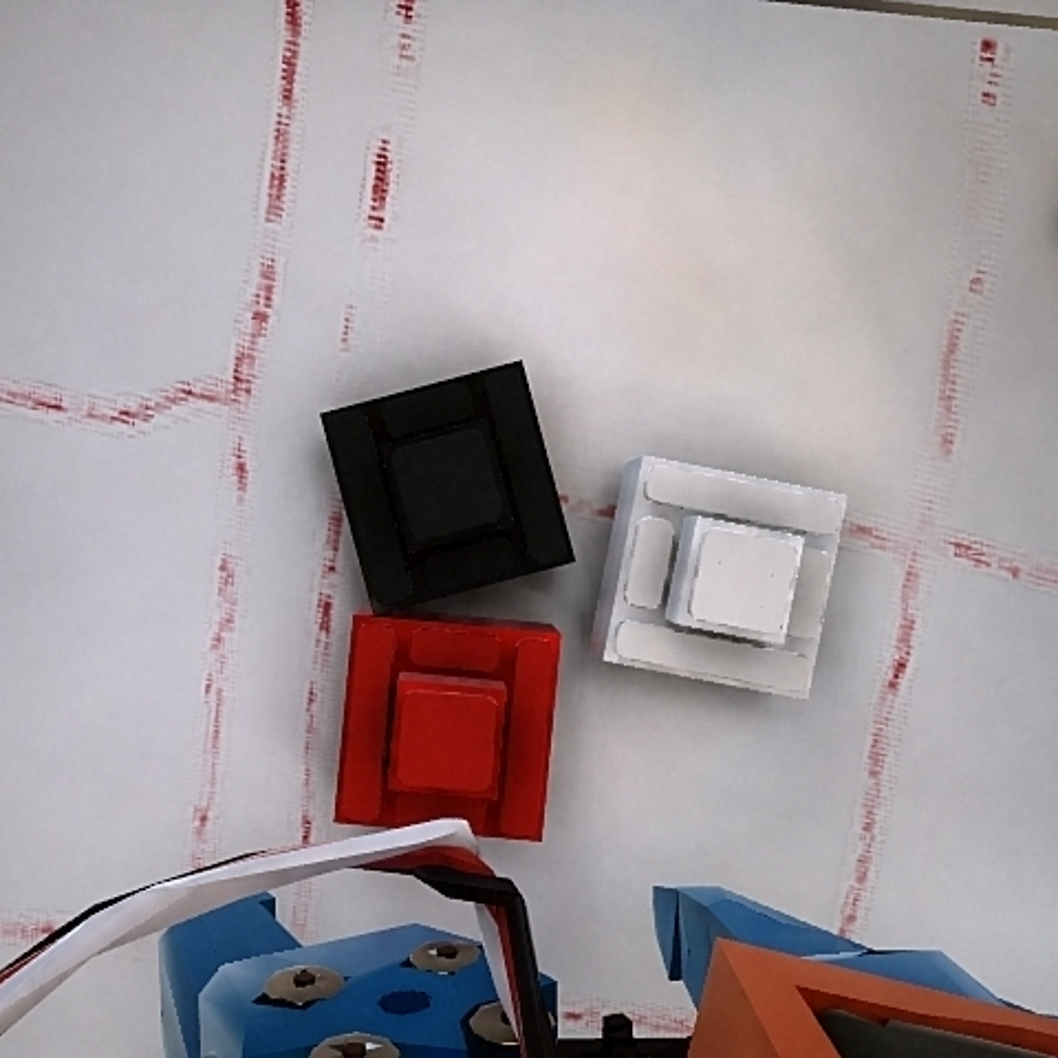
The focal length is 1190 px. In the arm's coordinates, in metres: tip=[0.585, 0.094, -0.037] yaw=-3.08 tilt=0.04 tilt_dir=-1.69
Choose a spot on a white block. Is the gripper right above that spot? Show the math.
White block: at (695, 585)
Spot straight below the gripper: (516, 818)
Offset right in the image ≈ 0.024 m
Offset up in the image ≈ 0.041 m
Image right, in the arm's axes = (cos(yaw), sin(yaw)) = (cos(-3.08), sin(-3.08)) = (-0.998, -0.062)
Image up, in the arm's axes = (-sin(yaw), cos(yaw)) = (0.062, -0.998)
Move = offset right × image right + offset up × image up = 0.024 × (-0.998, -0.062) + 0.041 × (0.062, -0.998) = (-0.021, -0.042) m
New position = tip + move = (0.585, 0.094) + (-0.021, -0.042) = (0.564, 0.052) m
Distance to move = √((-0.021)² + (-0.042)²) = 0.047 m
Lined up (within 0.02 m)? 0.047 ≥ 0.02, so no
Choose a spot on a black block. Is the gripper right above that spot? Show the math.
Black block: at (411, 457)
Spot straight below the gripper: (516, 818)
Offset right in the image ≈ -0.016 m
Offset up in the image ≈ 0.059 m
Image right, in the arm's axes = (cos(yaw), sin(yaw)) = (cos(-3.08), sin(-3.08)) = (-0.998, -0.062)
Image up, in the arm's axes = (-sin(yaw), cos(yaw)) = (0.062, -0.998)
Move = offset right × image right + offset up × image up = -0.016 × (-0.998, -0.062) + 0.059 × (0.062, -0.998) = (0.020, -0.058) m
New position = tip + move = (0.585, 0.094) + (0.020, -0.058) = (0.605, 0.036) m
Distance to move = √(0.020² + (-0.058)²) = 0.061 m
Lined up (within 0.02 m)? 0.061 ≥ 0.02, so no
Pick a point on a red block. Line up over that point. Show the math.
Red block: at (479, 719)
Spot straight below the gripper: (516, 818)
Offset right in the image ≈ -0.007 m
Offset up in the image ≈ 0.021 m
Image right, in the arm's axes = (cos(yaw), sin(yaw)) = (cos(-3.08), sin(-3.08)) = (-0.998, -0.062)
Image up, in the arm's axes = (-sin(yaw), cos(yaw)) = (0.062, -0.998)
Move = offset right × image right + offset up × image up = -0.007 × (-0.998, -0.062) + 0.021 × (0.062, -0.998) = (0.008, -0.021) m
New position = tip + move = (0.585, 0.094) + (0.008, -0.021) = (0.593, 0.073) m
Distance to move = √(0.008² + (-0.021)²) = 0.022 m
Lined up to begin with (within 0.02 m)? 0.022 ≥ 0.02, so no
